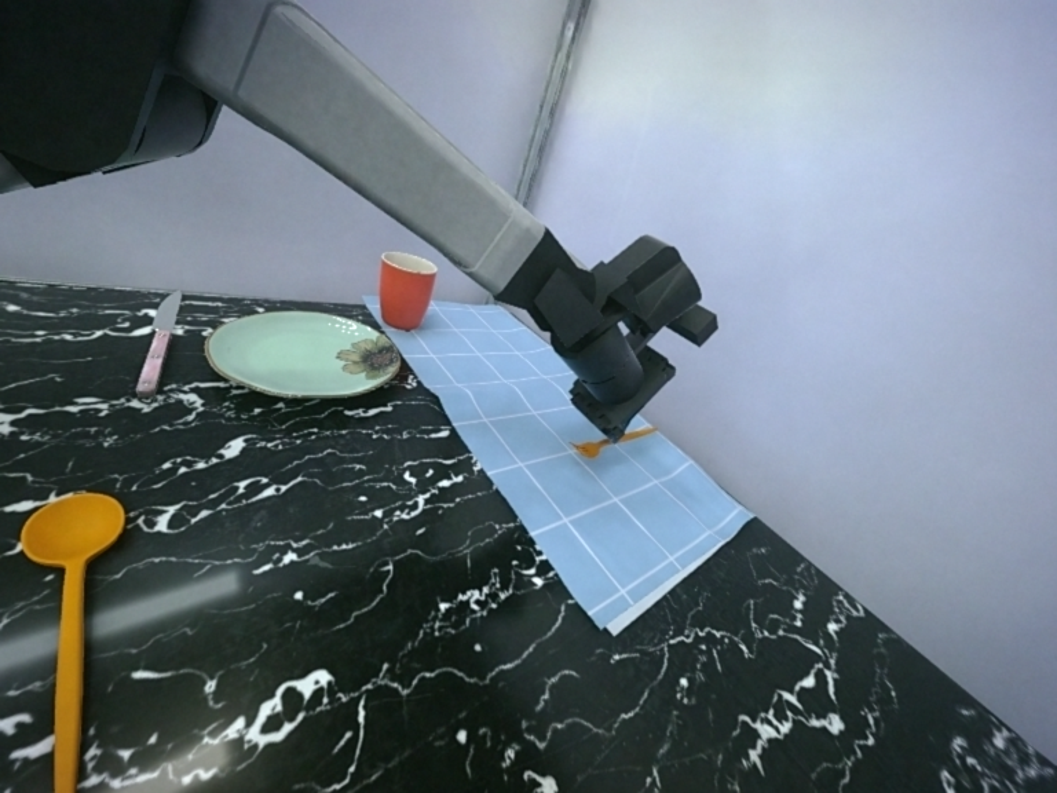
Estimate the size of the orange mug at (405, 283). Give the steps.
True span ≈ 12.4 cm
Edge pixels: (396, 328), (411, 254)
Span in pixels = √((411 − 396)² + (328 − 254)²) = 76 px
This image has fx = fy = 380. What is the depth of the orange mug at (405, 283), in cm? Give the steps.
Depth = focal length × true span ÷ span in pixels = 380 × 12.4 ÷ 76 = 62.0 cm
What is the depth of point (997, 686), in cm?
37.9
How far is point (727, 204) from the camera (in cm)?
51.4
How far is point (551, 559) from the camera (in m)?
0.34
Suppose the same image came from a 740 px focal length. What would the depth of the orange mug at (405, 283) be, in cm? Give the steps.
Depth = focal length × true span ÷ span in pixels = 740 × 12.4 ÷ 76 = 120.7 cm
